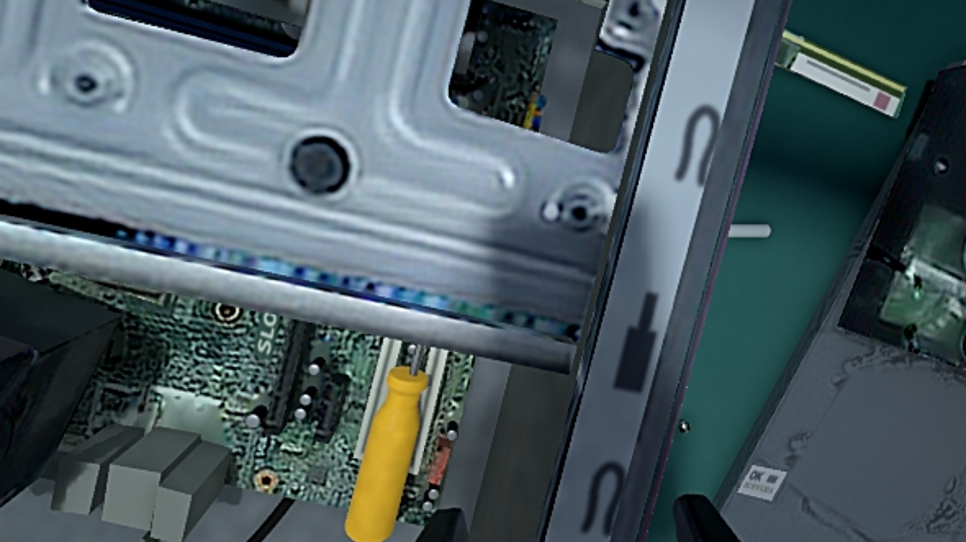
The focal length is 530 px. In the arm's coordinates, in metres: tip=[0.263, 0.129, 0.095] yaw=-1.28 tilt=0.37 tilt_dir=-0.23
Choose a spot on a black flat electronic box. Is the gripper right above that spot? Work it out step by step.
Black flat electronic box: pixel (898, 287)
Going straight down, the gripper lands at: (561, 501)
Error right in the image ≈ 0.198 m
Error up in the image ≈ -0.004 m
Image right, in the arm's axes = (cos(yaw), sin(yaw)) = (cos(-1.28), sin(-1.28)) = (0.287, -0.958)
Image up, in the arm's axes = (-sin(yaw), cos(yaw)) = (0.958, 0.287)
Move = error right · image right + error up · image up = 0.198 · (0.287, -0.958) + (-0.004) · (0.958, 0.287) = (0.053, -0.191) m
New position = tip + move = (0.263, 0.129) + (0.053, -0.191) = (0.316, -0.062) m
Distance to move = √(0.053² + (-0.191)²) = 0.198 m
Lined up (within 0.02 m)? 0.198 ≥ 0.02, so no
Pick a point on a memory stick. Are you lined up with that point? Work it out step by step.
Memory stick: pixel (852, 85)
Going straight down, the gripper lands at: (561, 501)
Error right in the image ≈ 0.196 m
Error up in the image ≈ 0.098 m
Image right, in the arm's axes = (cos(yaw), sin(yaw)) = (cos(-1.28), sin(-1.28)) = (0.287, -0.958)
Image up, in the arm's axes = (-sin(yaw), cos(yaw)) = (0.958, 0.287)
Move = error right · image right + error up · image up = 0.196 · (0.287, -0.958) + 0.098 · (0.958, 0.287) = (0.150, -0.160) m
New position = tip + move = (0.263, 0.129) + (0.150, -0.160) = (0.413, -0.031) m
Distance to move = √(0.150² + (-0.160)²) = 0.219 m
Lined up (within 0.02 m)? 0.219 ≥ 0.02, so no
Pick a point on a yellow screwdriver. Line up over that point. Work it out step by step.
Yellow screwdriver: pixel (380, 510)
Going straight down, the gripper lands at: (561, 501)
Error right in the image ≈ -0.053 m
Error up in the image ≈ -0.070 m
Image right, in the arm's axes = (cos(yaw), sin(yaw)) = (cos(-1.28), sin(-1.28)) = (0.287, -0.958)
Image up, in the arm's axes = (-sin(yaw), cos(yaw)) = (0.958, 0.287)
Move = error right · image right + error up · image up = -0.053 · (0.287, -0.958) + (-0.070) · (0.958, 0.287) = (-0.082, 0.031) m
New position = tip + move = (0.263, 0.129) + (-0.082, 0.031) = (0.181, 0.160) m
Distance to move = √((-0.082)² + 0.031²) = 0.088 m
Lined up before moving (within 0.02 m)? 0.088 ≥ 0.02, so no
